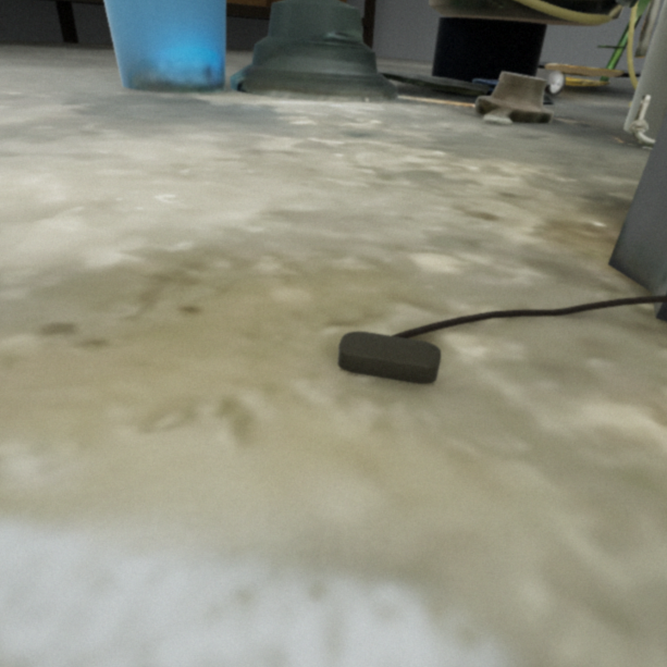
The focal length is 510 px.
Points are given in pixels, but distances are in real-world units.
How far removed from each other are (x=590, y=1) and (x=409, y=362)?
1088 mm

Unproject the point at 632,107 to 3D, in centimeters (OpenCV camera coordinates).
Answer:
(49.1, -36.8, 82.9)

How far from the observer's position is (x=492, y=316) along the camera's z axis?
0.231 metres

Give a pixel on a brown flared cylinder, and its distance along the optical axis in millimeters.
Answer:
[522, 90], 856 millimeters

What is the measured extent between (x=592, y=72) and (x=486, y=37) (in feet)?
1.580

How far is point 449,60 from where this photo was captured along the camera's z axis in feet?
4.047

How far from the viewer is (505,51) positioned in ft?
3.860

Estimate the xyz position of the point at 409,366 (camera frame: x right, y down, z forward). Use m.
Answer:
(0.028, 0.012, 0.182)

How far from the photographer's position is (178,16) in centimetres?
87.1

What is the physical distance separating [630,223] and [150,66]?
879 mm

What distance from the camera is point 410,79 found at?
1153 millimetres

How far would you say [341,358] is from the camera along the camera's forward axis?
0.189m

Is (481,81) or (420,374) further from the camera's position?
(481,81)

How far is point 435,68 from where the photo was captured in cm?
128.9

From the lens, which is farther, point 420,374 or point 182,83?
point 182,83

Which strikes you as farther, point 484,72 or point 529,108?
point 484,72

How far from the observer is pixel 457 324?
22.4cm

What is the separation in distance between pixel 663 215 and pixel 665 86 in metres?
0.617
